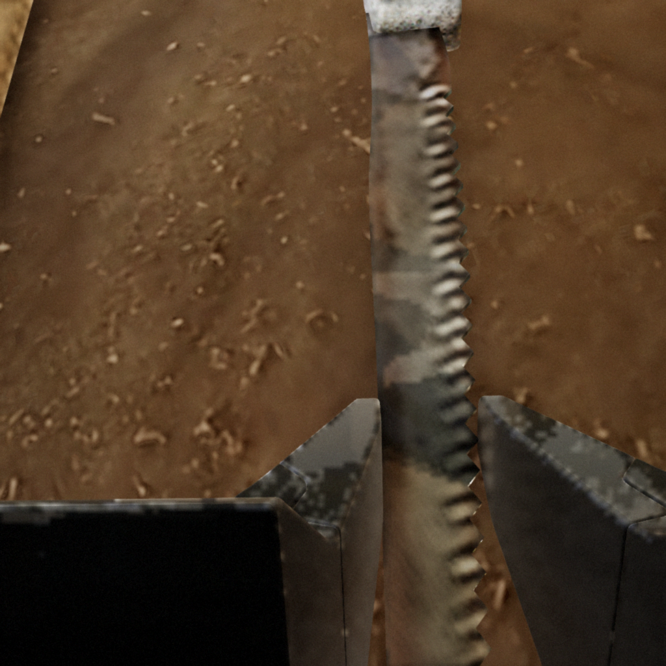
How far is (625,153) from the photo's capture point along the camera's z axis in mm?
198

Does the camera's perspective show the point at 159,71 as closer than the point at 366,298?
No

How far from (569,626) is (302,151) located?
0.18m

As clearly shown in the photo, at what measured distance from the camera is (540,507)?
0.08 m

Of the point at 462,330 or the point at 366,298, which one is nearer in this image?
the point at 462,330

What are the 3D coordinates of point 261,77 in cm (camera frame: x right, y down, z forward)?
(-2.7, -9.6, 23.7)

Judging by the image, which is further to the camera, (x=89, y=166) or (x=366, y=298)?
(x=89, y=166)

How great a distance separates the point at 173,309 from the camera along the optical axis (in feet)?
0.66

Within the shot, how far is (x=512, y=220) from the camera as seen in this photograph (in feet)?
0.64

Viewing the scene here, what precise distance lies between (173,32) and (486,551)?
22.7 centimetres

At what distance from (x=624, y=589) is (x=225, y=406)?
0.449ft

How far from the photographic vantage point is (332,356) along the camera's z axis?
0.18m

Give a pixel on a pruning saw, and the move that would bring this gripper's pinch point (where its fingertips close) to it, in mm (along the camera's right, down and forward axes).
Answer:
(415,174), offset (2, -50, 22)

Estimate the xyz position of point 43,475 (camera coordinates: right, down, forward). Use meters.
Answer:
(-0.084, 0.042, 0.184)

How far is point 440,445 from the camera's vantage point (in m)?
0.11

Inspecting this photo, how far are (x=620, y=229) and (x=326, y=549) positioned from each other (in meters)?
0.17

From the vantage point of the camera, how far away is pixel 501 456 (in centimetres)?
9.4

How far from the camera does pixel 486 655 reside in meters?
0.10
